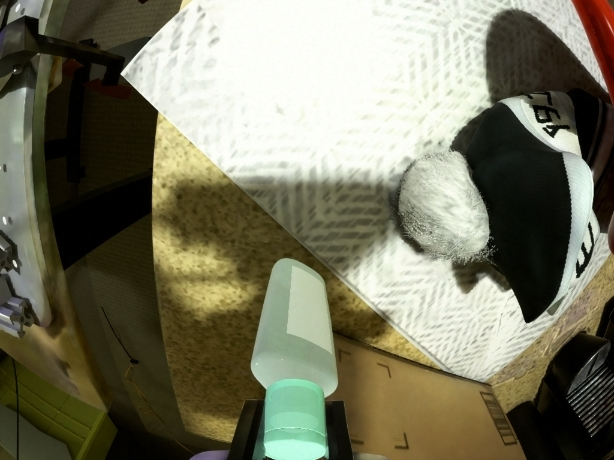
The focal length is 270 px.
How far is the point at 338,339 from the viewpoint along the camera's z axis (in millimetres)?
201

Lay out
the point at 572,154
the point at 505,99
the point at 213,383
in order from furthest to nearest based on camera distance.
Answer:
the point at 213,383 → the point at 505,99 → the point at 572,154

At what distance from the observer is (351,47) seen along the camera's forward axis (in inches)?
5.31

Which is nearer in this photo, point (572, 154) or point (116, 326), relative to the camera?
point (572, 154)

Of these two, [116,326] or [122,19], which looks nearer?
[122,19]

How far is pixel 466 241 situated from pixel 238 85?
15.4 cm

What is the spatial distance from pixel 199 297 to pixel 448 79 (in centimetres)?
23.8

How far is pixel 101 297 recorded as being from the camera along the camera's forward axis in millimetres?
1253

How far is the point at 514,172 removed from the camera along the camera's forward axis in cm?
9.0

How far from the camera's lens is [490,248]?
122mm

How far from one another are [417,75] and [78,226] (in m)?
0.38

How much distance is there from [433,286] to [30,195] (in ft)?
1.05

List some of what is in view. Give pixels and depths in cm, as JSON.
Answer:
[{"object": "clear bottle", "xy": [289, 320], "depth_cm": 11.3}]

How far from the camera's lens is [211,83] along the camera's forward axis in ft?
0.46

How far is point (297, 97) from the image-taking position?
146 mm

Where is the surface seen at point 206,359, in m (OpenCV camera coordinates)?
(-0.095, 0.123, 0.226)

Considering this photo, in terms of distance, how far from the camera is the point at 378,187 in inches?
6.56

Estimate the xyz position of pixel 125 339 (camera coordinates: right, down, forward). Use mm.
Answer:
(-1164, 704, 1370)
